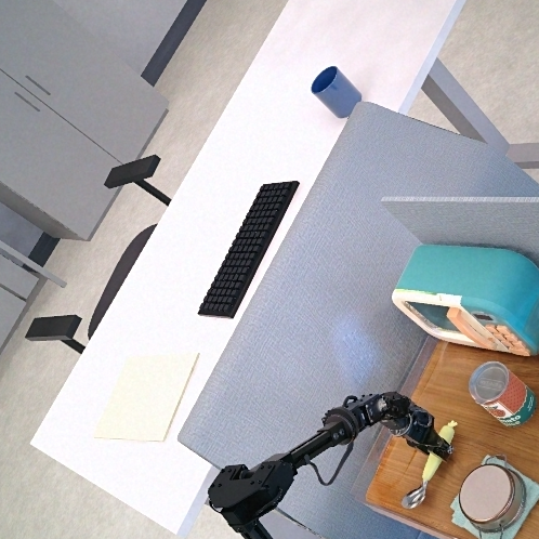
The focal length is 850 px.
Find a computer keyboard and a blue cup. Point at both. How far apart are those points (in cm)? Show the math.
Computer keyboard: pixel (248, 251), depth ≈ 192.3 cm
Blue cup: pixel (341, 93), depth ≈ 192.1 cm
Offset in the image plane ≈ 41.2 cm
Depth offset = 192.3 − 192.1 = 0.2 cm
Straight-line distance = √(offset in the image plane² + depth offset²) = √(41.2² + 0.2²) = 41.2 cm
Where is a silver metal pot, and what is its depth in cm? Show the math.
Position in the image: (496, 491)
Edges: (472, 470), (512, 525)
Size in the image = √((512 − 472)² + (525 − 470)²) = 68 px
Real size ≈ 9.4 cm
Depth = focal length × real size ÷ size in the image = 850 × 9.4 ÷ 68 = 117.5 cm
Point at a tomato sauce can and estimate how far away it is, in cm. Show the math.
Position in the image: (503, 403)
Edges: (475, 370), (529, 419)
Size in the image = √((529 − 475)² + (419 − 370)²) = 73 px
Real size ≈ 10.5 cm
Depth = focal length × real size ÷ size in the image = 850 × 10.5 ÷ 73 = 122.3 cm
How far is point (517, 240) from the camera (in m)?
1.234
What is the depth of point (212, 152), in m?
2.356
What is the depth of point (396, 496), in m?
1.342
